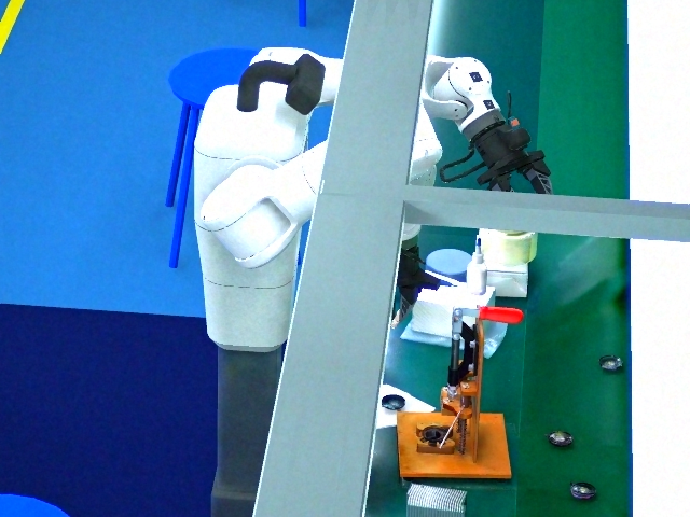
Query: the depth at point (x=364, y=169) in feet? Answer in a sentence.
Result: That's 8.8ft.
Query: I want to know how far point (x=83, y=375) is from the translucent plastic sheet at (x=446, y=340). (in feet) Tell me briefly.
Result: ~4.7ft
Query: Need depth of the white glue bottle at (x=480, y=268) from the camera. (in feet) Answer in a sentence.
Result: It's 15.6ft away.
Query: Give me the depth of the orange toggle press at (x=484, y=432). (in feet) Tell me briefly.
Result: Roughly 14.7ft.
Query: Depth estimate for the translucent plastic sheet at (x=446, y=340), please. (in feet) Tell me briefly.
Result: Depth: 15.6ft.
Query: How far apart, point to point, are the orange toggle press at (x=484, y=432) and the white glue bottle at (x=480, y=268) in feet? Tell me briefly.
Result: Straight line: 1.3ft.
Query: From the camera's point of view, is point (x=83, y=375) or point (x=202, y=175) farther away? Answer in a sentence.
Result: Point (x=83, y=375) is more distant.
